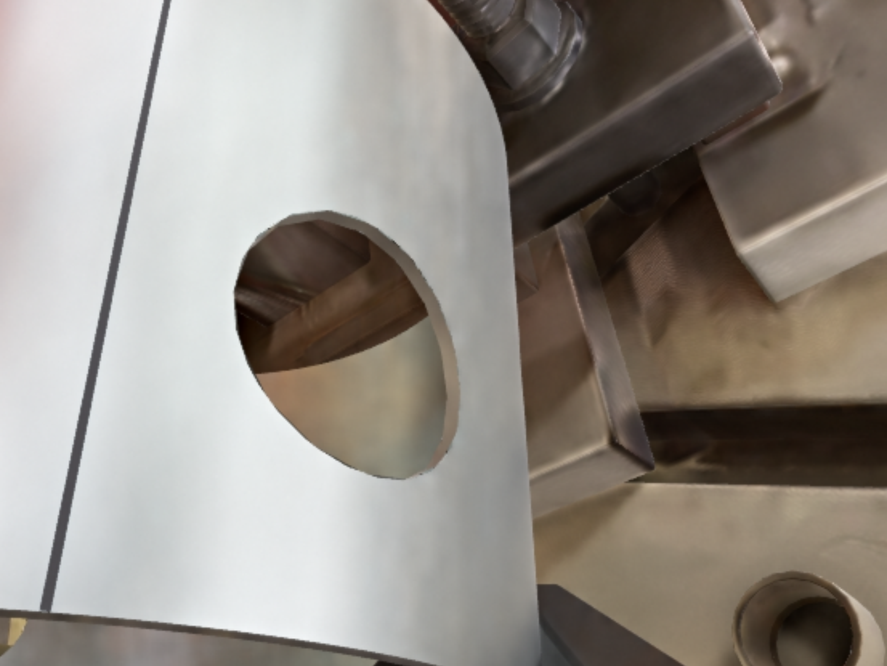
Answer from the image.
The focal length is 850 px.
<question>Distance from the jaw tips to the metal sleeve at <767, 618> along the approach axis? Answer in m. Round it. Leave out the unit.</question>
<answer>0.08</answer>
<question>My fingers vs the metal sleeve at <767, 618>: how far apart, left to right? Answer in m. Round it. Leave out the unit. Use signs: + is right.</question>
<answer>+0.07</answer>
